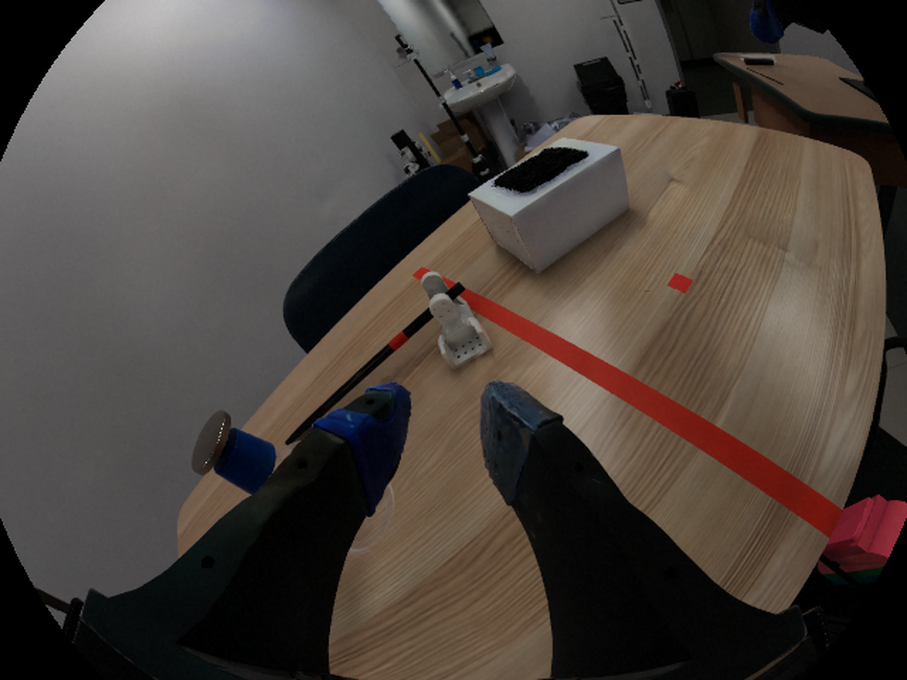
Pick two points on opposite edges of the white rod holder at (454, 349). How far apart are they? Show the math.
Actual span ≈ 9.9 cm
Edges: (424, 274), (472, 358)
Apparent span = √((472 − 424)² + (358 − 274)²) = 97 px
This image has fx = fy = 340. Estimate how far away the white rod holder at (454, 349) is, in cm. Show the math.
Distance from the camera = focal length × actual span / apparent span = 340 × 9.9 / 97 = 34.7 cm
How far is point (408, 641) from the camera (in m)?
0.175
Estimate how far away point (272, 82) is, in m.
0.987
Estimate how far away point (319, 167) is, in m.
1.223
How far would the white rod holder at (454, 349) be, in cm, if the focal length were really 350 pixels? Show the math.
Distance from the camera = focal length × actual span / apparent span = 350 × 9.9 / 97 = 35.7 cm
